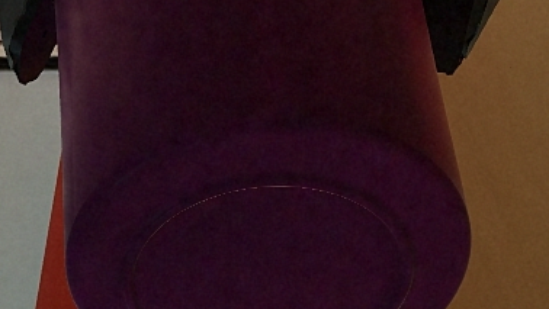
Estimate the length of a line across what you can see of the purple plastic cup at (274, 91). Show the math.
Real size ≈ 5.3 cm
Edge pixels: (61, 137), (434, 58)
Size in pixels = √((434 - 61)² + (137 - 58)²) = 381 px
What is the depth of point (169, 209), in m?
0.088
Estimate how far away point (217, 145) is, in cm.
8.2
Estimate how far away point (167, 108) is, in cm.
8.6
